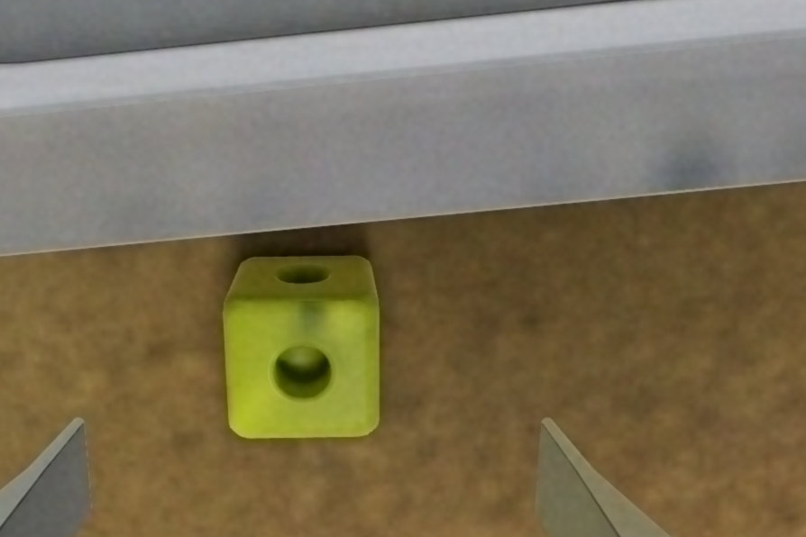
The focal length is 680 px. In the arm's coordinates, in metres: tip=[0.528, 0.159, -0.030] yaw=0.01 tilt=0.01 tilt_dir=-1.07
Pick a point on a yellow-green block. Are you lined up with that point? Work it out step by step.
Yellow-green block: pixel (284, 340)
Going straight down, the gripper lands at: (316, 375)
Gap right in the picture ≈ -0.006 m
Gap up in the picture ≈ 0.012 m
Picture right, in the arm's axes = (cos(yaw), sin(yaw)) = (cos(0.01), sin(0.01)) = (1.000, 0.010)
Picture up, in the arm's axes = (-sin(yaw), cos(yaw)) = (-0.010, 1.000)
Move = gap right * picture right + gap up * picture up = -0.006 * (1.000, 0.010) + 0.012 * (-0.010, 1.000) = (-0.006, 0.012) m
Target = tip + move = (0.528, 0.159) + (-0.006, 0.012) = (0.522, 0.171) m
Length of the move = sqrt((-0.006)^2 + 0.012^2) = 0.013 m
Lined up (within 0.02 m)? 0.013 < 0.02, so yes
